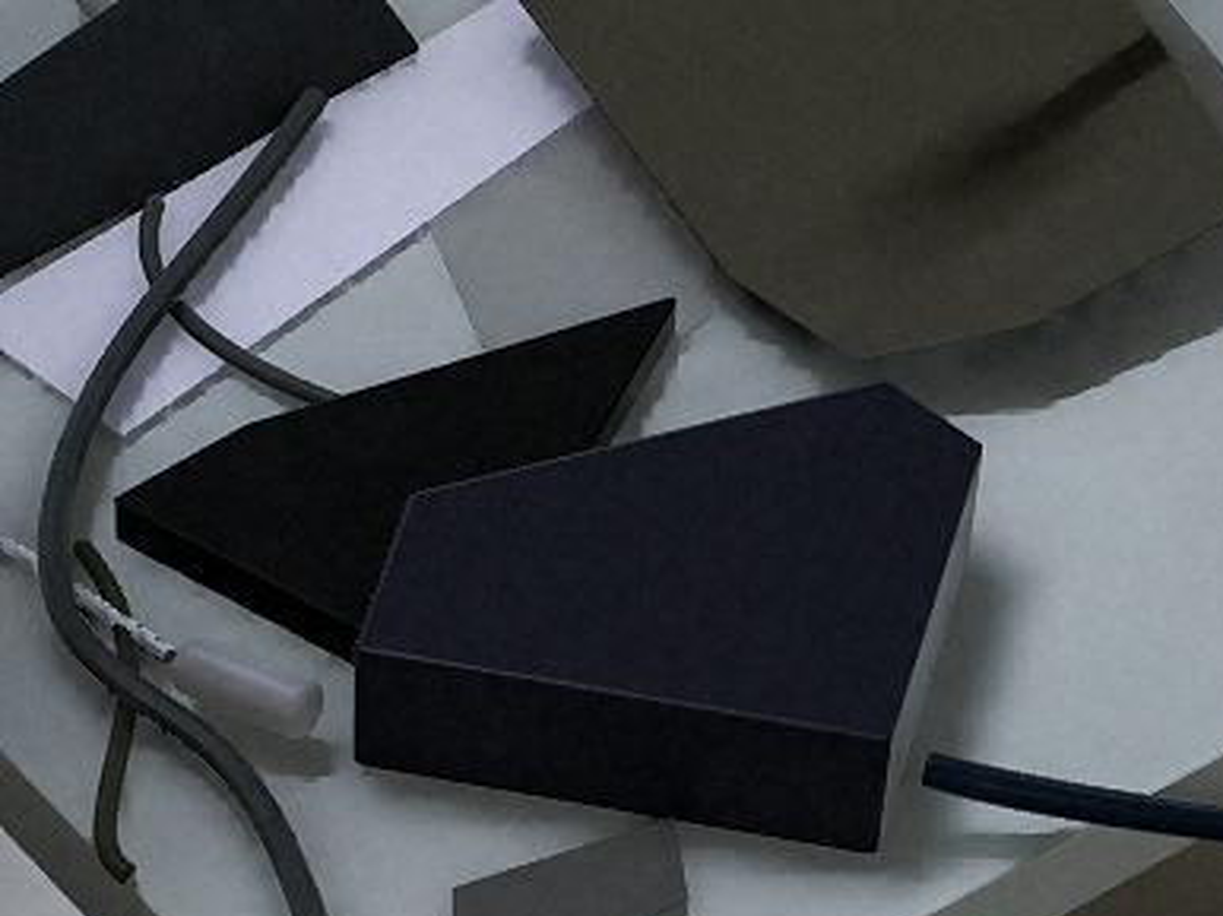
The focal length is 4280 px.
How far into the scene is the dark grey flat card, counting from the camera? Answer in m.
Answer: 0.879
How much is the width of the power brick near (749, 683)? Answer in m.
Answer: 0.119
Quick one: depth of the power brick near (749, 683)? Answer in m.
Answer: 0.881
